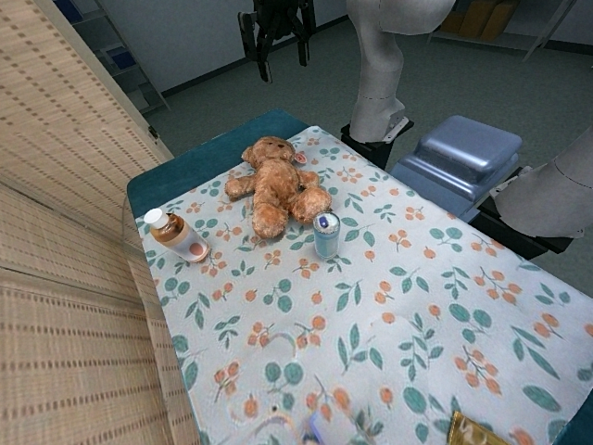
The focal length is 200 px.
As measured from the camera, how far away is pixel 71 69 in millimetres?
548

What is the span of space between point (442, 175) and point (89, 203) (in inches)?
51.26

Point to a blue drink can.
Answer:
(326, 226)

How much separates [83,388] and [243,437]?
1.075ft

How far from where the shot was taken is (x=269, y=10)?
0.320m

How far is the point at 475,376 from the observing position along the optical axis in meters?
0.342

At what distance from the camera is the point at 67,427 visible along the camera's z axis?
335 millimetres

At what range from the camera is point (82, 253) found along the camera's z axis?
0.636 meters

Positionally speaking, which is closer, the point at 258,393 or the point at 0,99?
the point at 258,393

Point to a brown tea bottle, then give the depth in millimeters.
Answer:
(182,238), 439 millimeters

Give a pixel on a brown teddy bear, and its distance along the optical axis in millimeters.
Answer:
(277,189), 543 millimeters

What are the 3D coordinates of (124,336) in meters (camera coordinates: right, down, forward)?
(-0.453, 0.299, 0.521)

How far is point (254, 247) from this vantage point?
0.531 m

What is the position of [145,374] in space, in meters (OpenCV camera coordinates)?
(-0.399, 0.399, 0.521)

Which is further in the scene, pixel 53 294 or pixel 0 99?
pixel 0 99

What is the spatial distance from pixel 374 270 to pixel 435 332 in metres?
0.155

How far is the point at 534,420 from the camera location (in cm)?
30.7

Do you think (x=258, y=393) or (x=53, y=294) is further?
(x=53, y=294)

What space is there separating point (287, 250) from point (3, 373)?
498mm

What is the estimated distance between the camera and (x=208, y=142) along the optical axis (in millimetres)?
833
